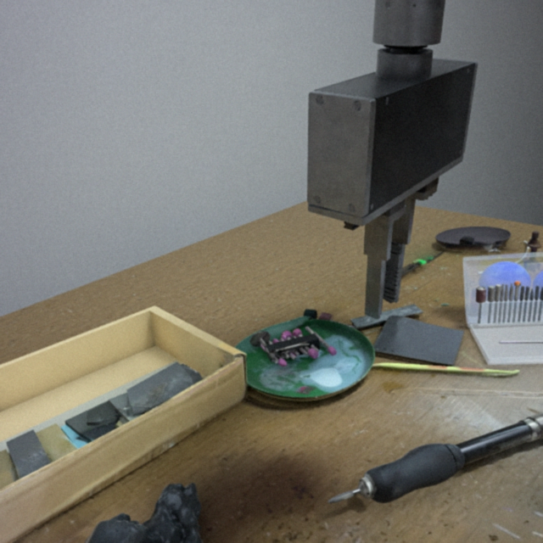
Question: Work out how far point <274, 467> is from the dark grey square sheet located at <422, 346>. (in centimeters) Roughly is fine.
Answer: around 19 cm

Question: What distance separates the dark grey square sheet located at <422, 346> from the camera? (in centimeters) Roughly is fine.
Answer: around 50 cm

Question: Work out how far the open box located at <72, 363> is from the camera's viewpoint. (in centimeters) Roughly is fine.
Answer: around 49 cm

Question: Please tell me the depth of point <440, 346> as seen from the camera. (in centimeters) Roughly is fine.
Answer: around 50 cm

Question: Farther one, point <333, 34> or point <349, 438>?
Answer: point <333, 34>

